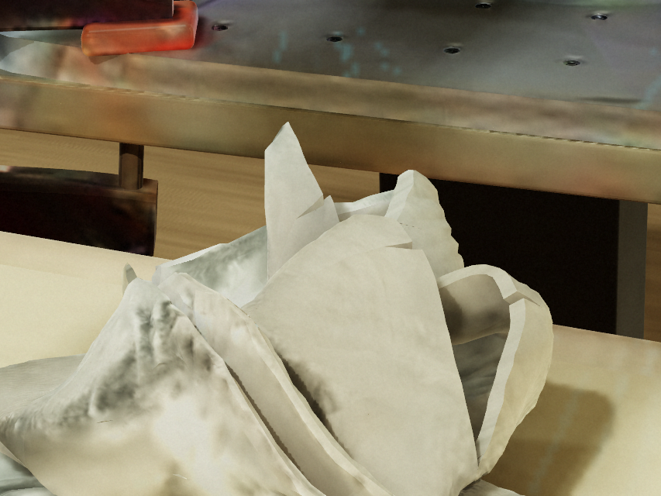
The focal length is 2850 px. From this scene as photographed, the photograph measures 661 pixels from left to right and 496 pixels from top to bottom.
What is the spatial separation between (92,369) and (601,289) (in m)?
0.410

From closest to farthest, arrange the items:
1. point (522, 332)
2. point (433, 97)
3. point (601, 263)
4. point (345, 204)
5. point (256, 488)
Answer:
point (256, 488) < point (522, 332) < point (345, 204) < point (433, 97) < point (601, 263)

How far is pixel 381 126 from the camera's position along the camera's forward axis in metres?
0.912

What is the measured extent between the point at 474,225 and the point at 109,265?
0.734 feet

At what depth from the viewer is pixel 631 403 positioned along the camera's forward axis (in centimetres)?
77.1

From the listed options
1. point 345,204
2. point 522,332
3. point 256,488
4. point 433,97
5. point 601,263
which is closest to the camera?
point 256,488

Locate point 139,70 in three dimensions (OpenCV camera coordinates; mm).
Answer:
(-63, -58, 932)

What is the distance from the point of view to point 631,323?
1.075m

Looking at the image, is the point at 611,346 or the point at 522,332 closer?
the point at 522,332

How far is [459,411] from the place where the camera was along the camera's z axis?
2.194 feet

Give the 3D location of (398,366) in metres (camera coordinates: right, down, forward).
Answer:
(0.016, 0.028, 0.667)

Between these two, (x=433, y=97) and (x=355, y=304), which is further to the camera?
(x=433, y=97)

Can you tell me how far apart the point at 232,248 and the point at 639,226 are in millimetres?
338

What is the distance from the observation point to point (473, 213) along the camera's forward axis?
103.9 centimetres

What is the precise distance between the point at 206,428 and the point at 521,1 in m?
0.352

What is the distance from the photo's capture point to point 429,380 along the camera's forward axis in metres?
0.667

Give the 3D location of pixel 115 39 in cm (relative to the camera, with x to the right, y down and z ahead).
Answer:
(-7.0, -6.8, 92.7)

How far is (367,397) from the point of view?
66.2cm

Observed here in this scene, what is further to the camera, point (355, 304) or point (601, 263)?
point (601, 263)

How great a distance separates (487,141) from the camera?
90.3cm

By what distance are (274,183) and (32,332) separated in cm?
12.3

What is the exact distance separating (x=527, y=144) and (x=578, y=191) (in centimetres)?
2.2

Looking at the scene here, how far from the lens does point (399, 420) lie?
662 millimetres
